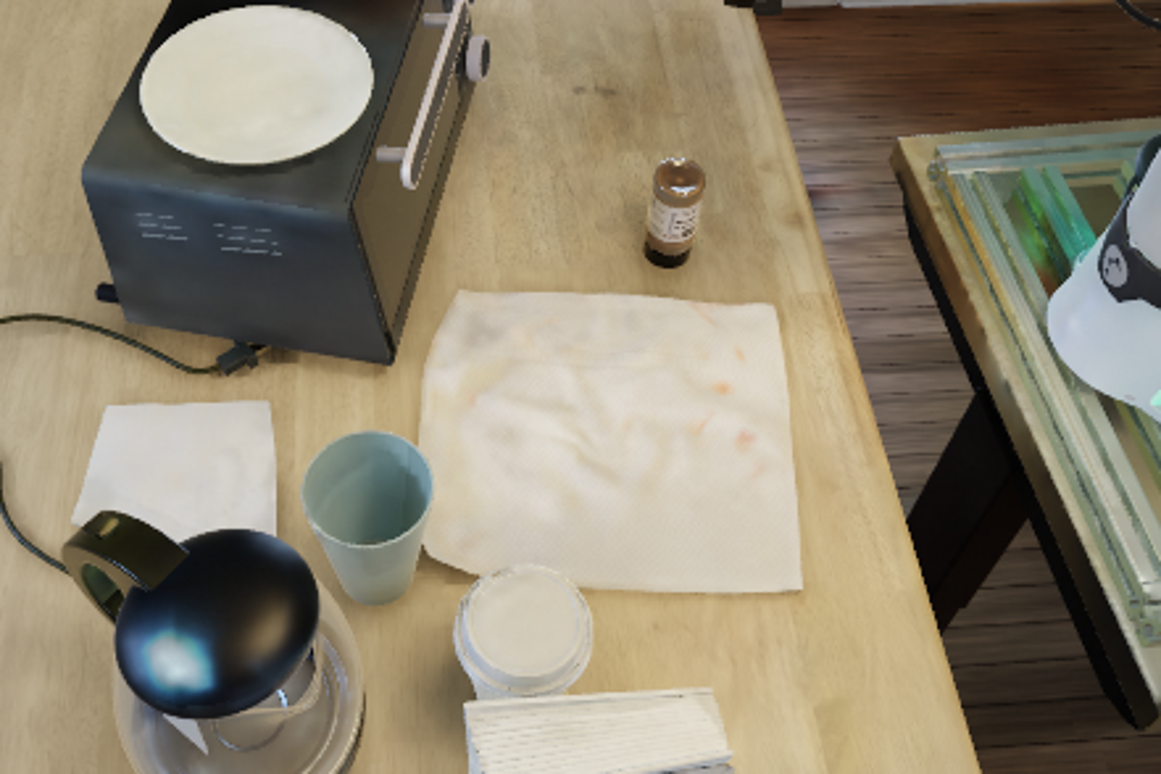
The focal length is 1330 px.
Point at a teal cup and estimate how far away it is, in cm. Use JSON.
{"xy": [364, 538], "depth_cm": 101.1}
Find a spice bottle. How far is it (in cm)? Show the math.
Pixel: (672, 217)
Endpoints: (667, 255), (683, 158)
Apparent span = √((683 − 667)² + (255 − 158)²) = 98 px
Actual span ≈ 8.9 cm
Distance = focal length × actual span ÷ apparent span = 1330 × 8.9 ÷ 98 = 120.8 cm
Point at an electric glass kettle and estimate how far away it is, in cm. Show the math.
Pixel: (227, 606)
Endpoints: (113, 699), (346, 623)
Apparent span = √((346 − 113)² + (699 − 623)²) = 245 px
Actual span ≈ 14.1 cm
Distance = focal length × actual span ÷ apparent span = 1330 × 14.1 ÷ 245 = 76.5 cm
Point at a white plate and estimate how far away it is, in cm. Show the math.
Pixel: (209, 88)
Endpoints: (142, 101), (370, 69)
Apparent span = √((370 − 142)² + (101 − 69)²) = 230 px
Actual span ≈ 17.2 cm
Distance = focal length × actual span ÷ apparent span = 1330 × 17.2 ÷ 230 = 99.5 cm
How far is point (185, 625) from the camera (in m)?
0.74
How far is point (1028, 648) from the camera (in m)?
1.92
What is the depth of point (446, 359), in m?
1.12
